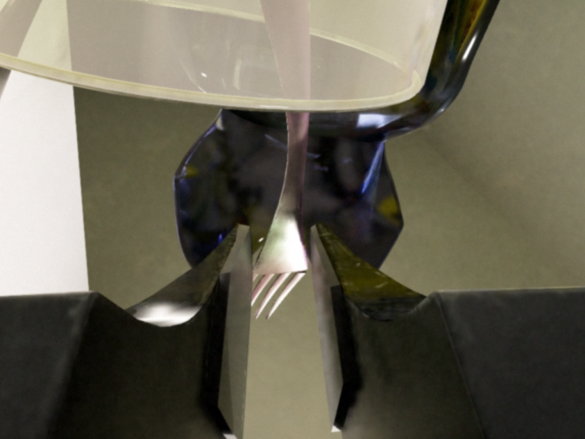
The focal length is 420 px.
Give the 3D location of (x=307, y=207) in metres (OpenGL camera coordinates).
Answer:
(0.015, 0.012, -0.416)

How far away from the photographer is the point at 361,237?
0.405 metres

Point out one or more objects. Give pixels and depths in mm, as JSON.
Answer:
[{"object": "fork", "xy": [276, 248], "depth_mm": 143}]

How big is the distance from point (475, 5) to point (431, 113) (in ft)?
0.307

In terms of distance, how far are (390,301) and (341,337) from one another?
0.58 inches

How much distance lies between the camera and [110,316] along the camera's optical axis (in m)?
0.038

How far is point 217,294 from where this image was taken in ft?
0.308

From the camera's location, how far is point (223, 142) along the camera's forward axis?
399 mm

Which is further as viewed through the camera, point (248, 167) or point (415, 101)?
point (248, 167)

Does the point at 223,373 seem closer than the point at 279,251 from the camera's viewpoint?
Yes

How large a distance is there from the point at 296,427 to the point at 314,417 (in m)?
0.090

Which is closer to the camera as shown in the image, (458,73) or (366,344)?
(366,344)

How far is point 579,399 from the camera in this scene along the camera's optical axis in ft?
0.098

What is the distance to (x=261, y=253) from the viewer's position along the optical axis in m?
0.145

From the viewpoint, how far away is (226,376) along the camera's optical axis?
0.294ft

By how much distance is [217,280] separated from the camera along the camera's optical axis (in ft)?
0.310

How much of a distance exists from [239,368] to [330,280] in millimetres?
39

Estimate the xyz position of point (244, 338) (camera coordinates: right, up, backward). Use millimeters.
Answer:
(-14, -35, -124)
